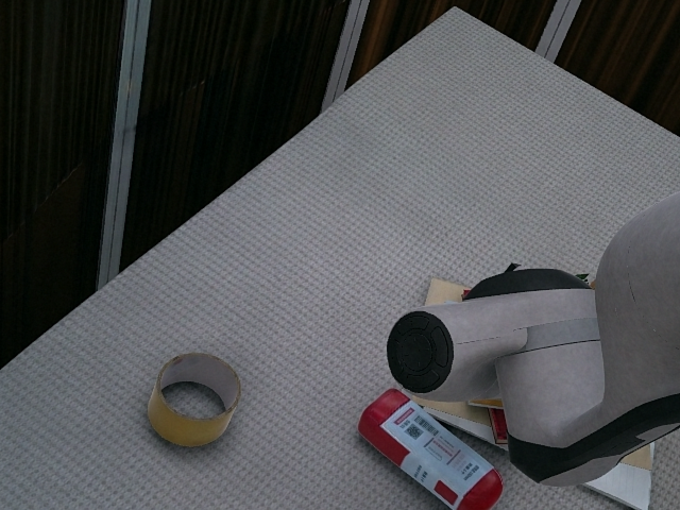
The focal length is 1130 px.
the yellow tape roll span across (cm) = 8.1
